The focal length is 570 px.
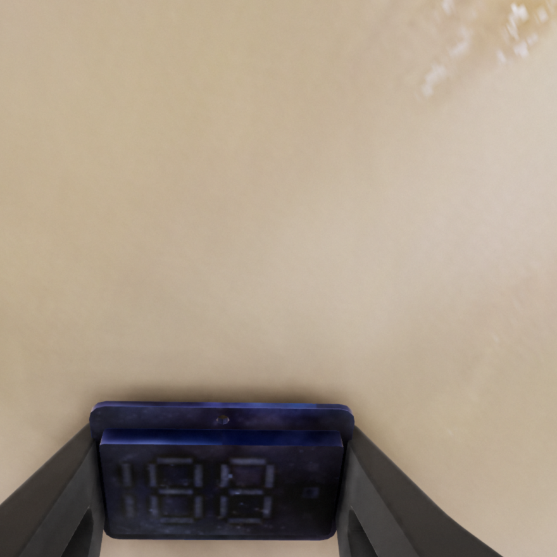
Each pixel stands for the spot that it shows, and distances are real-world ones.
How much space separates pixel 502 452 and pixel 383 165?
6.7 centimetres

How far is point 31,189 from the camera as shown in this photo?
0.083 metres

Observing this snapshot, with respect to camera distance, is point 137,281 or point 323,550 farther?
point 323,550

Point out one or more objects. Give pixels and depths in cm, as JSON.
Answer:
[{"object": "dark blue display board", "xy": [235, 471], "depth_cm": 9.5}]

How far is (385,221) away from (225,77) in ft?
0.108

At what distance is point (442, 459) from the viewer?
0.117 meters

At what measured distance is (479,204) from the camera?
9.1 centimetres

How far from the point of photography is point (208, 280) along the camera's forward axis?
0.306 feet

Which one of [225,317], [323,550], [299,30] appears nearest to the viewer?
[299,30]

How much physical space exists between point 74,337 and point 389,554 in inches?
2.35

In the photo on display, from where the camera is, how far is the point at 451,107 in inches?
3.27

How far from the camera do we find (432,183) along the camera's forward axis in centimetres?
8.8

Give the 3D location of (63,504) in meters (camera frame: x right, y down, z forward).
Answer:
(-0.030, 0.031, 0.077)

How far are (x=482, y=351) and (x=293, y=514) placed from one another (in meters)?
0.044

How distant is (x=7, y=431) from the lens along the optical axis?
105 millimetres

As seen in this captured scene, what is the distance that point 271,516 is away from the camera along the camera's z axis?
101 millimetres

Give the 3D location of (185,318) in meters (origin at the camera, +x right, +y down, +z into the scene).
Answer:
(-0.016, 0.007, 0.096)

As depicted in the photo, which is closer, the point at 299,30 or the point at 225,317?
the point at 299,30
